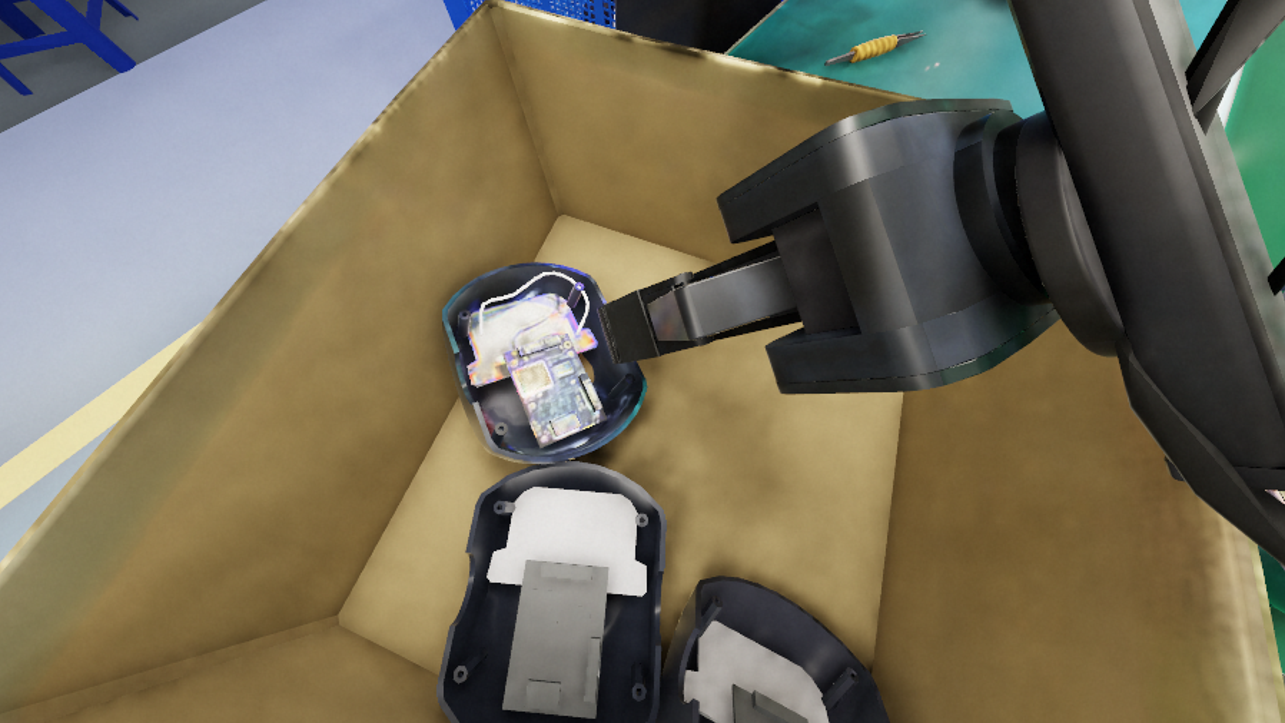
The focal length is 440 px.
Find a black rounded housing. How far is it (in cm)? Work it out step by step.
Position in the image: (557, 613)
Opposite edges: (457, 613), (659, 621)
Apparent size = √((659 - 457)² + (621 - 613)²) = 202 px
Physical size ≈ 9.0 cm
Depth = focal length × physical size / apparent size = 440 × 9.0 / 202 = 19.6 cm
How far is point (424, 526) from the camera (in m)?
0.239
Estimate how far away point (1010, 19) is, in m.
0.451
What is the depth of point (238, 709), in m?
0.141
